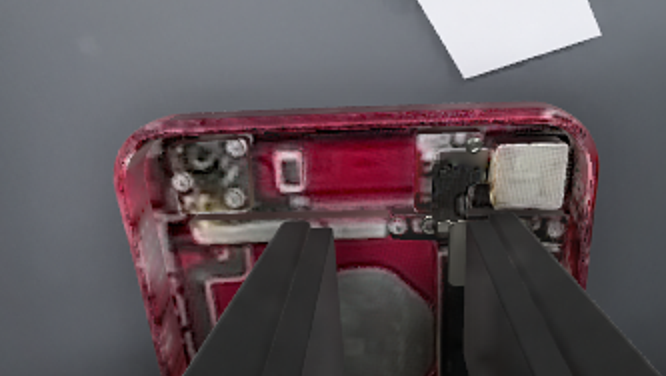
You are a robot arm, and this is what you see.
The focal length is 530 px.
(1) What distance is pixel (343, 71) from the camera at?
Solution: 8 cm
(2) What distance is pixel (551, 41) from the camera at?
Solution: 7 cm
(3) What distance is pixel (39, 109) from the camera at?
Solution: 8 cm
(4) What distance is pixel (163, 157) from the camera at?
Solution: 8 cm
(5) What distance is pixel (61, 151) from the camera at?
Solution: 8 cm
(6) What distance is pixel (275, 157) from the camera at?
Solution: 8 cm
